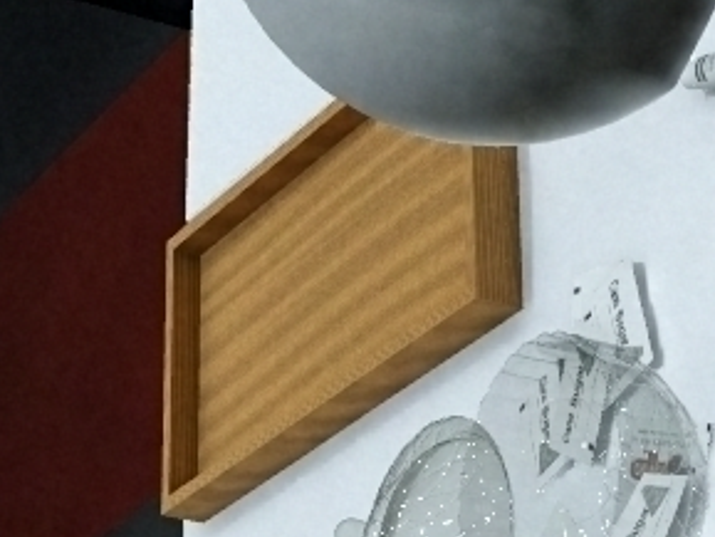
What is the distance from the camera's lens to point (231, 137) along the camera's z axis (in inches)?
66.20

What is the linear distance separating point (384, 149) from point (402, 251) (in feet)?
0.209

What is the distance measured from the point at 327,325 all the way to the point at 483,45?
943 millimetres

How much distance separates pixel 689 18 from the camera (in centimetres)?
59.5

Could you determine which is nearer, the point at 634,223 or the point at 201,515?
the point at 634,223

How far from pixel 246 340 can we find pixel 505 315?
0.828ft

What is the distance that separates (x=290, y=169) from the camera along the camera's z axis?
1572mm

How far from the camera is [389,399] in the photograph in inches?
57.42

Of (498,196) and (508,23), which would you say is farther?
(498,196)

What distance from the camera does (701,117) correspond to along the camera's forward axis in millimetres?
1273

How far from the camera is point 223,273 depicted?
1633mm

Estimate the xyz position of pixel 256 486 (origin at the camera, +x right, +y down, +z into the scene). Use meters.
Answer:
(-0.052, 0.112, 1.561)

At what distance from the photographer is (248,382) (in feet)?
5.179

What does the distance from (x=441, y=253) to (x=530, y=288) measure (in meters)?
0.075

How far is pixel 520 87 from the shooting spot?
58.3 cm

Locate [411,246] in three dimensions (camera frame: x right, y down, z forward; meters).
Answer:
(0.026, -0.011, 1.454)

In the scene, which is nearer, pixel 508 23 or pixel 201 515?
pixel 508 23
